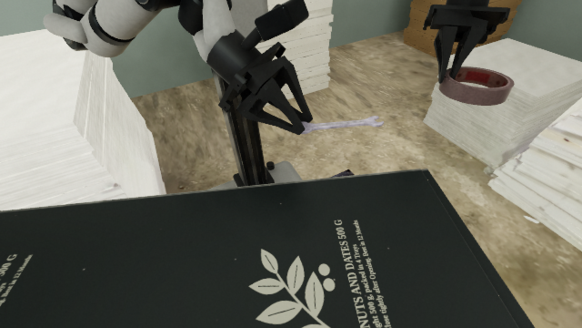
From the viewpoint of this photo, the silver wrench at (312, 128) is 35.7 centimeters away.
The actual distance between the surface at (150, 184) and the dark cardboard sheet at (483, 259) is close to 131.7 centimeters.
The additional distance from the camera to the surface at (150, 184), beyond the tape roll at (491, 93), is 88.8 centimeters.
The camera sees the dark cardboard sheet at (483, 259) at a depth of 27.0 centimeters.
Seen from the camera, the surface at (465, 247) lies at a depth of 27.9 centimeters.
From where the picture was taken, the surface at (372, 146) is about 172.7 centimeters away.
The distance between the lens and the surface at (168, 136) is 189.6 centimeters.
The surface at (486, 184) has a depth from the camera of 146.4 centimeters.
